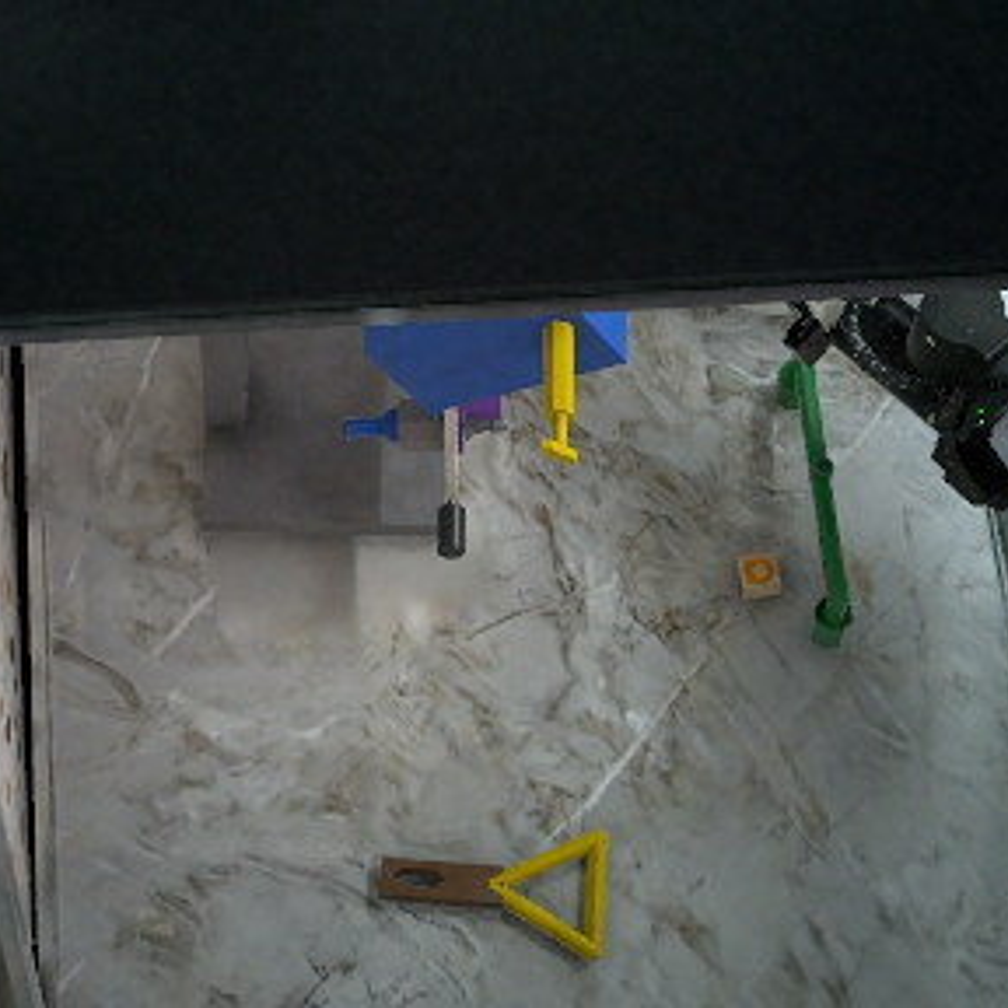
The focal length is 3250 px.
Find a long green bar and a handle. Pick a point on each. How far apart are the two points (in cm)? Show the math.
Long green bar: at (820, 631), depth ~ 235.1 cm
Handle: at (470, 890), depth ~ 225.8 cm
Gap across the image ~ 31.0 cm
Depth gap = 235.1 - 225.8 = 9.3 cm
Straight-line distance = sqrt(gap across the image**2 + depth gap**2) = sqrt(31.0**2 + 9.3**2) = 32.4 cm
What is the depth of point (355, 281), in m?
1.124
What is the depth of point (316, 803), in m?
2.300
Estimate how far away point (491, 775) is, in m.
2.314
